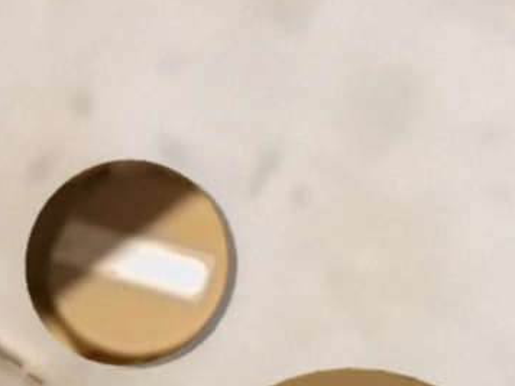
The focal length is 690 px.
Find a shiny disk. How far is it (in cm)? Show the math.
Pixel: (141, 285)
Endpoints: (127, 159), (127, 365)
Size in the image = 365 − 159 = 206 px
Actual size ≈ 5.5 cm
Distance = focal length × actual size / size in the image = 690 × 5.5 / 206 = 18.4 cm
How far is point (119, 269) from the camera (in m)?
0.184
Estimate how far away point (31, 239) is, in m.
0.186
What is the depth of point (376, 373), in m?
0.091
